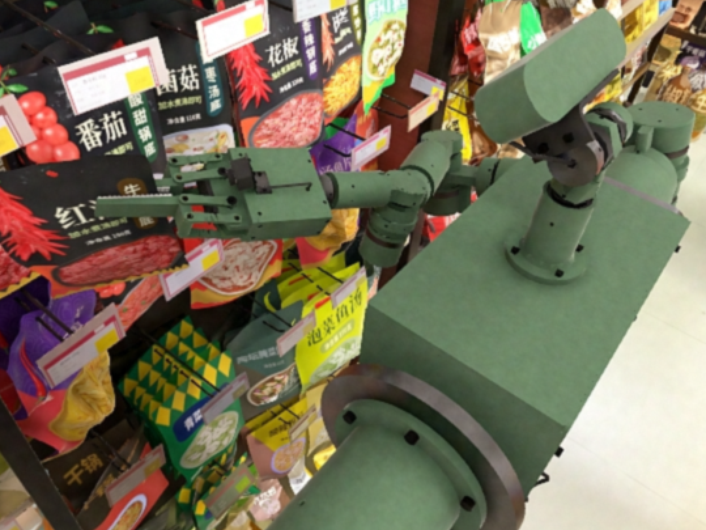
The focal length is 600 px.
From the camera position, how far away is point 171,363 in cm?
108.6

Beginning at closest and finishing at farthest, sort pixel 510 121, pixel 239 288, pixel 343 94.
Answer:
1. pixel 510 121
2. pixel 343 94
3. pixel 239 288

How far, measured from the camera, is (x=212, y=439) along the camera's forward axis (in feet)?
3.892

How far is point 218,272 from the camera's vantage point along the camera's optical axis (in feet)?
3.446

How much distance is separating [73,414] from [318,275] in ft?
2.015

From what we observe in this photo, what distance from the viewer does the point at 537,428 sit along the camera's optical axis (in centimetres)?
42.8

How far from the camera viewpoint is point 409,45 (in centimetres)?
115.4

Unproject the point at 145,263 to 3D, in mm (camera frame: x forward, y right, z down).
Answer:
(669, -230, -1)

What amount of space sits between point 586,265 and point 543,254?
0.044 metres

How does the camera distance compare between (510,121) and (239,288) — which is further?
(239,288)

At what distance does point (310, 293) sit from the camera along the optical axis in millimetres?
1255

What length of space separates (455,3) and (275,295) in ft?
2.110

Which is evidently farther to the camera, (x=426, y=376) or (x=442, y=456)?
(x=426, y=376)

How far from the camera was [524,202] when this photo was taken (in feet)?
1.916

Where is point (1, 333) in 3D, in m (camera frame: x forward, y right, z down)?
(0.764, -0.445, 0.086)

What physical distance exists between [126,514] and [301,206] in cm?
74.5

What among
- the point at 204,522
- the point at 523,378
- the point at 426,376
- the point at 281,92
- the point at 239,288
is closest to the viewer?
the point at 523,378

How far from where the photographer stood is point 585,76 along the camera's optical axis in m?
0.420

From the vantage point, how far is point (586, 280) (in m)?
0.513

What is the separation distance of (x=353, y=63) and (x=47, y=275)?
57.5 centimetres

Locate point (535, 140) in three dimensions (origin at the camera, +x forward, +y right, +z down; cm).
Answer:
(43.1, 13.1, -8.9)

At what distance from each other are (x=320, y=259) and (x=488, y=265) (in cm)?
67.0

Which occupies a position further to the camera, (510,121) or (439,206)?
(439,206)
